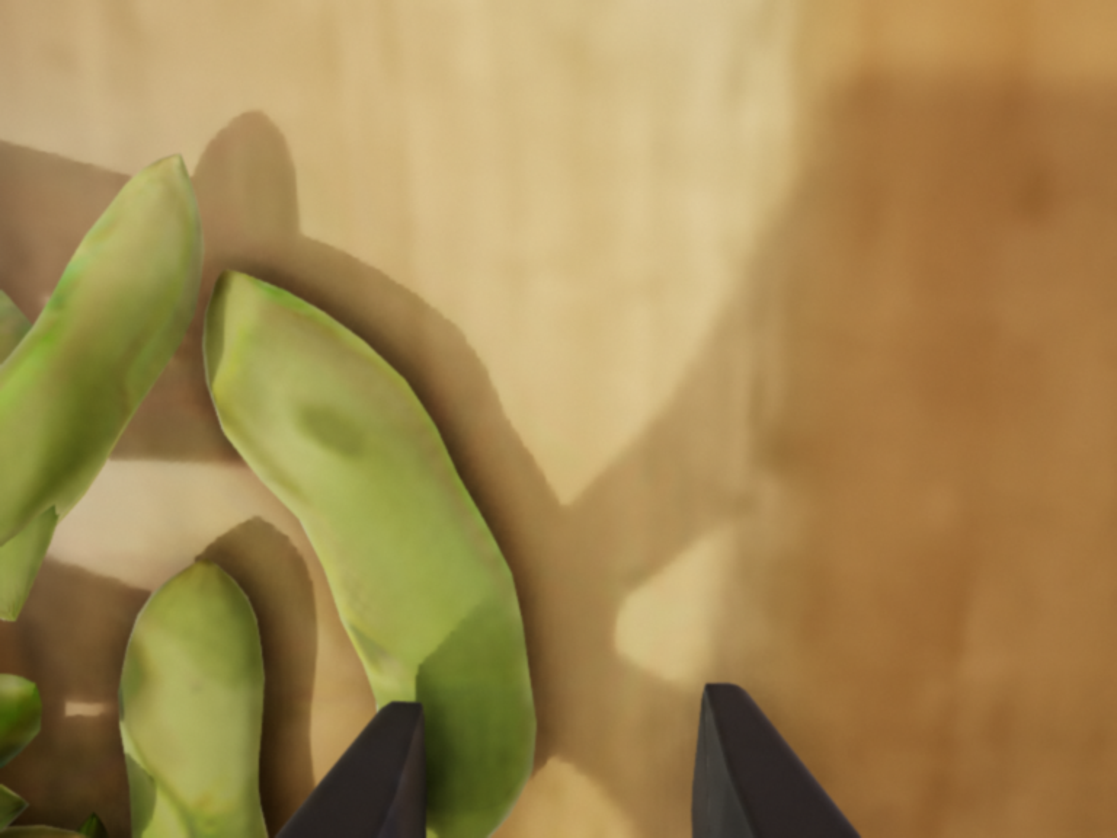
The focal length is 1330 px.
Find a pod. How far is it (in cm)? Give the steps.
Location: (99, 328)
Opposite edges: (39, 317), (151, 388)
Size in pixels = sqrt((151 - 39)**2 + (388 - 317)**2) = 133 px
True size ~ 1.0 cm
Distance = focal length * true size / size in pixels = 1330 * 1.0 / 133 = 10.0 cm
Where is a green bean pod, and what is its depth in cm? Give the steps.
Location: (218, 704)
Opposite edges: (119, 700), (262, 697)
Size in pixels = sqrt((262 - 119)**2 + (700 - 697)**2) = 143 px
True size ~ 1.3 cm
Distance = focal length * true size / size in pixels = 1330 * 1.3 / 143 = 12.1 cm
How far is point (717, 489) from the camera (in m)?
0.118
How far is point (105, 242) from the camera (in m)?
0.099
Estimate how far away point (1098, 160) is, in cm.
10.6
